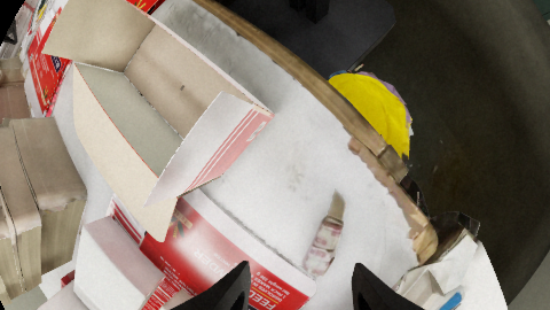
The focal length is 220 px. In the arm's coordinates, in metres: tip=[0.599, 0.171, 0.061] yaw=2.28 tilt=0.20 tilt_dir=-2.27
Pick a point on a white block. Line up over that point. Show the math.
White block: pixel (109, 271)
Going straight down, the gripper lands at: (305, 197)
Offset right in the image ≈ -0.249 m
Offset up in the image ≈ -0.098 m
Image right, in the arm's axes = (cos(yaw), sin(yaw)) = (cos(2.28), sin(2.28)) = (-0.651, 0.759)
Image up, in the arm's axes = (-sin(yaw), cos(yaw)) = (-0.759, -0.651)
Move = offset right * image right + offset up * image up = -0.249 * (-0.651, 0.759) + (-0.098) * (-0.759, -0.651) = (0.236, -0.125) m
New position = tip + move = (0.599, 0.171) + (0.236, -0.125) = (0.835, 0.046) m
Length of the move = sqrt(0.236^2 + (-0.125)^2) = 0.267 m
Lined up already (within 0.02 m)? 0.267 >= 0.02, so no
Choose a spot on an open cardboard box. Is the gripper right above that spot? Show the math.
Open cardboard box: pixel (212, 118)
Going straight down, the gripper lands at: (305, 197)
Offset right in the image ≈ -0.046 m
Offset up in the image ≈ 0.074 m
Image right, in the arm's axes = (cos(yaw), sin(yaw)) = (cos(2.28), sin(2.28)) = (-0.651, 0.759)
Image up, in the arm's axes = (-sin(yaw), cos(yaw)) = (-0.759, -0.651)
Move = offset right * image right + offset up * image up = -0.046 * (-0.651, 0.759) + 0.074 * (-0.759, -0.651) = (-0.026, -0.083) m
New position = tip + move = (0.599, 0.171) + (-0.026, -0.083) = (0.573, 0.088) m
Length of the move = sqrt((-0.026)^2 + (-0.083)^2) = 0.087 m
Lined up (within 0.02 m)? 0.087 >= 0.02, so no
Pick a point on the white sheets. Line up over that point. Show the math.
White sheets: pixel (445, 271)
Going straight down, the gripper lands at: (305, 197)
Offset right in the image ≈ 0.209 m
Offset up in the image ≈ -0.112 m
Image right, in the arm's axes = (cos(yaw), sin(yaw)) = (cos(2.28), sin(2.28)) = (-0.651, 0.759)
Image up, in the arm's axes = (-sin(yaw), cos(yaw)) = (-0.759, -0.651)
Move = offset right * image right + offset up * image up = 0.209 * (-0.651, 0.759) + (-0.112) * (-0.759, -0.651) = (-0.051, 0.232) m
New position = tip + move = (0.599, 0.171) + (-0.051, 0.232) = (0.548, 0.403) m
Length of the move = sqrt((-0.051)^2 + 0.232^2) = 0.238 m
Lined up already (within 0.02 m)? 0.238 >= 0.02, so no
